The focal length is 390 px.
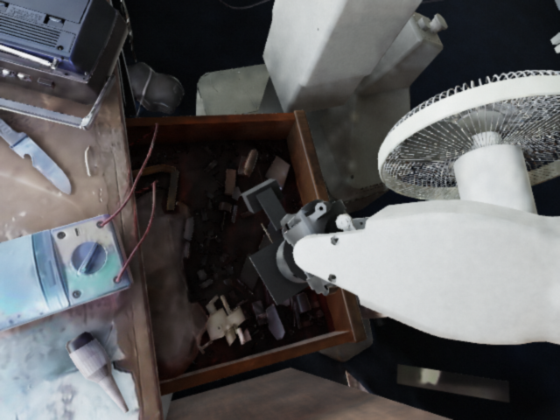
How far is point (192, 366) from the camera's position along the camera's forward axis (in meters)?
0.577

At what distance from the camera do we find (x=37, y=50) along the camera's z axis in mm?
456

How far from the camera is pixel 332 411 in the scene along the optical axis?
2.023 feet

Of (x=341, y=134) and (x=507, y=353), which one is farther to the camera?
(x=507, y=353)

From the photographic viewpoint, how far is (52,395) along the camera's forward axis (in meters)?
0.429

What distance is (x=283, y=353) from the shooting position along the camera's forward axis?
1.880ft

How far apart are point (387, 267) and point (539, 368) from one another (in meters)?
1.495

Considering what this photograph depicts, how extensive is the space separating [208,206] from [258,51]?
1071 millimetres

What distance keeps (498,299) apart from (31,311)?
0.439 m

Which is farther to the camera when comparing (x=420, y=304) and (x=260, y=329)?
(x=260, y=329)

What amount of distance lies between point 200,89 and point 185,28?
1.689 ft

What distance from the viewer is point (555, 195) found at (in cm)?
165.1

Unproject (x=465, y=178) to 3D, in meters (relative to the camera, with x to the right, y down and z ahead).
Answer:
(0.245, -0.042, 0.512)

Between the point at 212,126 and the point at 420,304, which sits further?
the point at 212,126

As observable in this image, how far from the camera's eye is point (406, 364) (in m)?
1.289

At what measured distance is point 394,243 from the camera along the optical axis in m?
0.277

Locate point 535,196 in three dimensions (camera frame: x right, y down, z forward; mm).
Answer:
(1068, -57, 1625)
